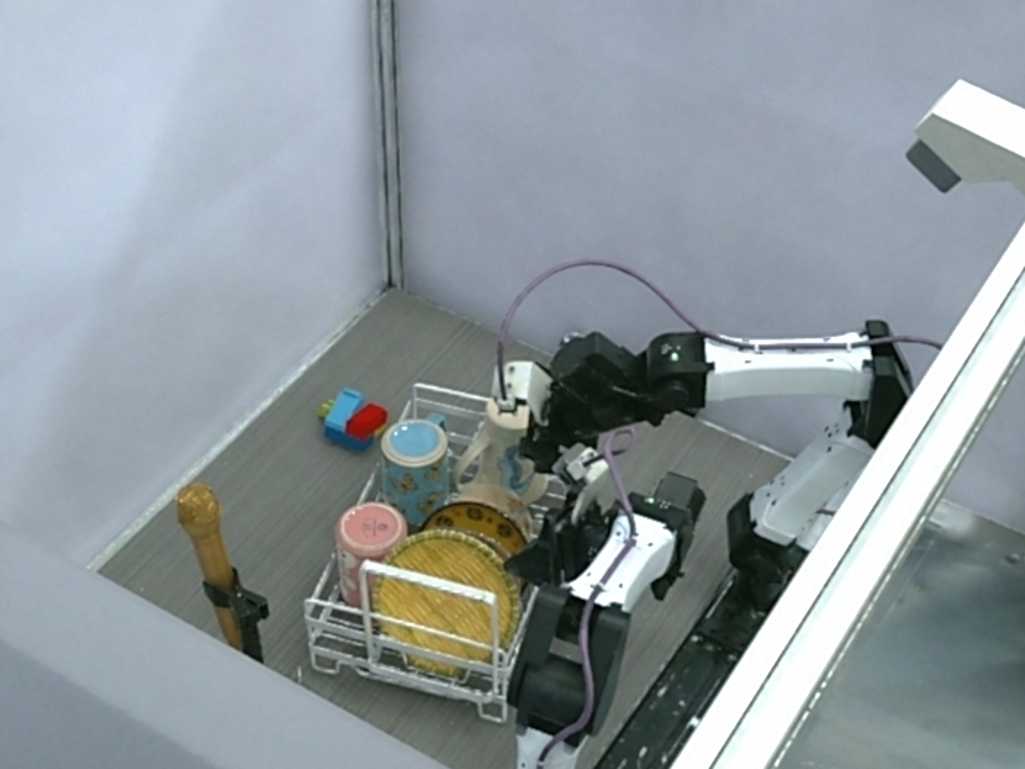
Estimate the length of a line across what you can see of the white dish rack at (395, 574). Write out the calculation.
Real size ≈ 16.8 cm
Opposite edges: (363, 615), (498, 650)
Size in pixels = sqrt((498 - 363)^2 + (650 - 615)^2) = 139 px
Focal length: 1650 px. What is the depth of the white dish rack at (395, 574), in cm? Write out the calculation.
Depth = focal length * real size / size in pixels = 1650 * 16.8 / 139 = 199.4 cm
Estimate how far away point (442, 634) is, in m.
1.924
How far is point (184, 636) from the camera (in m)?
0.947
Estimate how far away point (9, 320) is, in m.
1.882
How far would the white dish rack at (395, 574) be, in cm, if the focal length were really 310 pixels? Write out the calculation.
Depth = focal length * real size / size in pixels = 310 * 16.8 / 139 = 37.5 cm
